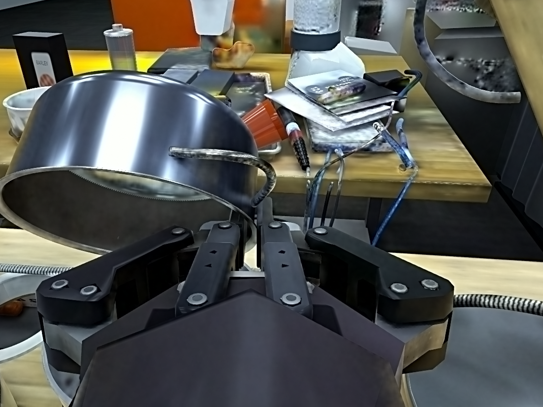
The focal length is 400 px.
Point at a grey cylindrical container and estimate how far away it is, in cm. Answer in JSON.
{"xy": [123, 45], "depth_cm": 98.0}
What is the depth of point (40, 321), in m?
0.125
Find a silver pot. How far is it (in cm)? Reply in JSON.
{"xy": [130, 151], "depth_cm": 14.8}
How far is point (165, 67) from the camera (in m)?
1.108
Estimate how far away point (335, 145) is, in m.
0.708
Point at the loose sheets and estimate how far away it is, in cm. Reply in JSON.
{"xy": [329, 117], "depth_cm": 75.6}
